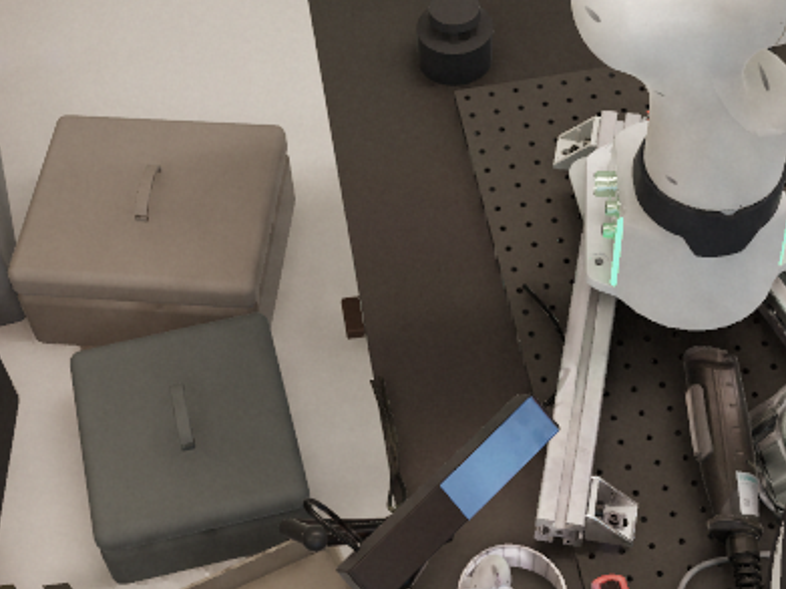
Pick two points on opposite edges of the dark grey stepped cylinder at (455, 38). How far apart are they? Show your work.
Real size ≈ 7.9 cm
Edge pixels: (416, 38), (492, 38)
Size in the image = 492 − 416 = 76 px
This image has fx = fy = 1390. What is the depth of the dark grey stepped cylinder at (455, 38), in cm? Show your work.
Depth = focal length × real size / size in the image = 1390 × 7.9 / 76 = 144.5 cm
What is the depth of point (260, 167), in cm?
216.0
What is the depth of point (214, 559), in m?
1.97
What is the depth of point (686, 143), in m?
1.04
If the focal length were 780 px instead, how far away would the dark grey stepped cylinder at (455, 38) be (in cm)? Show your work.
Depth = focal length × real size / size in the image = 780 × 7.9 / 76 = 81.1 cm
